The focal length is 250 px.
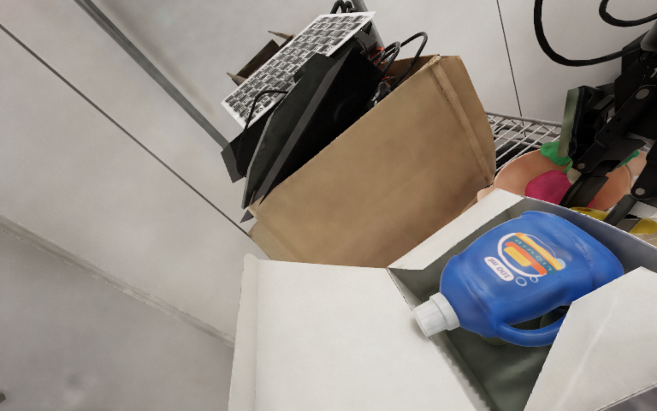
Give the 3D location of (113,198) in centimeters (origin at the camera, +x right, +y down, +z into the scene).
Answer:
(-63.6, -2.1, 75.1)

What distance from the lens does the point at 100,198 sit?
29.20 inches

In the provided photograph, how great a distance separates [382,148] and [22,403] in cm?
87.0

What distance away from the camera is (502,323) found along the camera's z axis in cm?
15.9

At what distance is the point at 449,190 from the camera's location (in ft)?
1.234

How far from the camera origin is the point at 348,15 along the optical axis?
0.476 meters

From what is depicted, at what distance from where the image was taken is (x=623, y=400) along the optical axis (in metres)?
0.116

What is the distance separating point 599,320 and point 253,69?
74.3 cm

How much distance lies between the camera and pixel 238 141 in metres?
0.487

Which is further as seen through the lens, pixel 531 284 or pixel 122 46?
pixel 122 46

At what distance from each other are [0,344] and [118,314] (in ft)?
0.843

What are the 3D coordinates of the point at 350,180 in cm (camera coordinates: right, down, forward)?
(3.0, -3.4, 34.5)

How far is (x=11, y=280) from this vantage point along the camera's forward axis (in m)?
0.636

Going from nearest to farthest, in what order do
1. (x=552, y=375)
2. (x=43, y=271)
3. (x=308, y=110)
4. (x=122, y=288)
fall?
1. (x=552, y=375)
2. (x=308, y=110)
3. (x=43, y=271)
4. (x=122, y=288)

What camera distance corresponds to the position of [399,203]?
0.358 m

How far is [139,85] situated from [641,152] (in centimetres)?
93.6

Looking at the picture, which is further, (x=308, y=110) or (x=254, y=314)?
(x=308, y=110)

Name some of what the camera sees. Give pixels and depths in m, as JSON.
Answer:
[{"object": "blue bottle", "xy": [500, 275], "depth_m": 0.163}]
